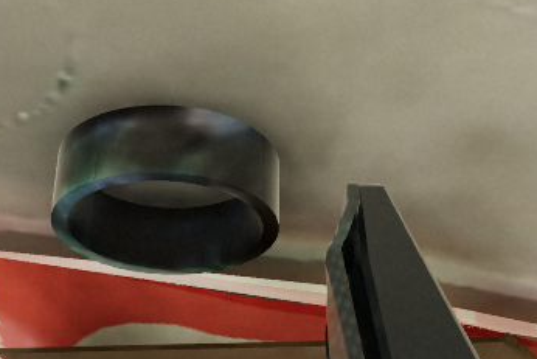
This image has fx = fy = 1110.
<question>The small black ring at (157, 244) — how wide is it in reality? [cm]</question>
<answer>2.1</answer>
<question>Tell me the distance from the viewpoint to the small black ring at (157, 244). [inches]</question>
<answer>4.5</answer>
